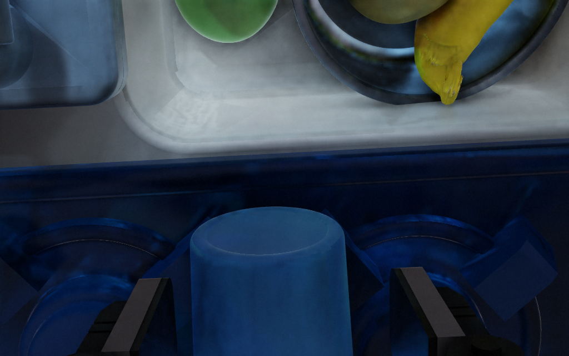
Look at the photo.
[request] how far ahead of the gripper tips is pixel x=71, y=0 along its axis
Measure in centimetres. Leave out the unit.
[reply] 4.4
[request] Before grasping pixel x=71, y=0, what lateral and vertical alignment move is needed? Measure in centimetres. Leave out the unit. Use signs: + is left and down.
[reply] (5.4, -7.0)
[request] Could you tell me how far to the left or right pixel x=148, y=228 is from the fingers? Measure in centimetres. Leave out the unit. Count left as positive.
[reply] 3.9
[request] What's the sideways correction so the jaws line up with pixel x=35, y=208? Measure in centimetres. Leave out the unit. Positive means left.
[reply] 7.2
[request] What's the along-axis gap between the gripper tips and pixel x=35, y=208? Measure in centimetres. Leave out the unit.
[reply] 5.4
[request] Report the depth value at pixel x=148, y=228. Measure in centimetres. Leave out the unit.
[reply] 20.5
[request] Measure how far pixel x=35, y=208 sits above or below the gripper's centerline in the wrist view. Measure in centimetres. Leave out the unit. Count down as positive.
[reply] -1.1
